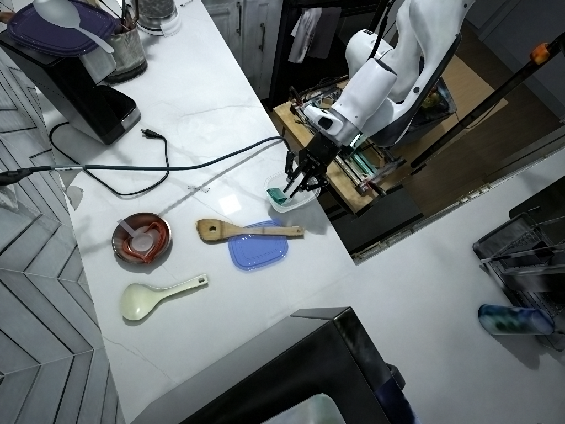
<question>Camera-to-metal spoon @ (69, 20) range (inches)? Format: JSON</question>
<answer>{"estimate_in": 20.7}</answer>
<question>Compute the depth of the blue lunchbox lid @ (269, 248) in camera coordinates. Give it in inches. Format: JSON</question>
<answer>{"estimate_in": 26.5}</answer>
<question>Tell me how far into the scene the wooden spatula @ (225, 231) sits, measured from the camera. Give it in inches. Format: JSON</question>
<answer>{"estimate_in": 26.1}</answer>
<question>I want to know how far the spot at pixel (257, 191) is from the camera. Give it in inches. Format: JSON</question>
<answer>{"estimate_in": 29.2}</answer>
<question>What's the range from the camera to the spot at pixel (486, 302) (inches)? Format: JSON</question>
<answer>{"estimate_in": 29.0}</answer>
